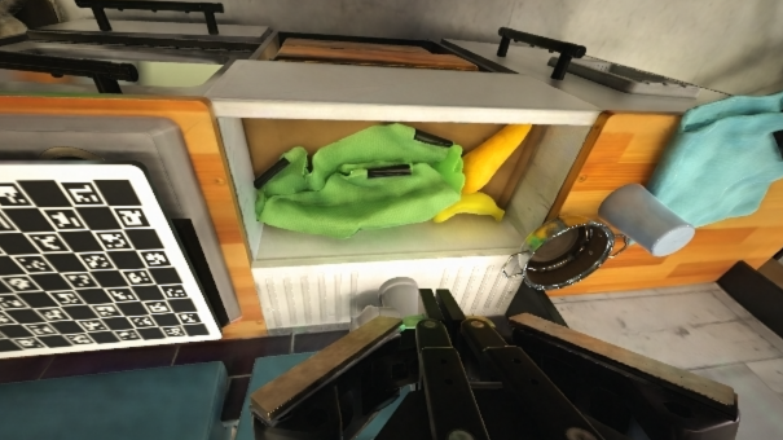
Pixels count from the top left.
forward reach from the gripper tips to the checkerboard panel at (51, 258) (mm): 62
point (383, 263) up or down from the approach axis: down
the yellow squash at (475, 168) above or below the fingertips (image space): above
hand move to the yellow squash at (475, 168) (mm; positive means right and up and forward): [81, 70, 190]
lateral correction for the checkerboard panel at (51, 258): left
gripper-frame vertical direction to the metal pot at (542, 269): down
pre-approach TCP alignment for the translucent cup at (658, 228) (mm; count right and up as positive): [230, 18]
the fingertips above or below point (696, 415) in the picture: above
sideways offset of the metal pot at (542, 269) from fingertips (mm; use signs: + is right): 178
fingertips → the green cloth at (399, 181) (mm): 209
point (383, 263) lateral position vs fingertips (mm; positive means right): -20
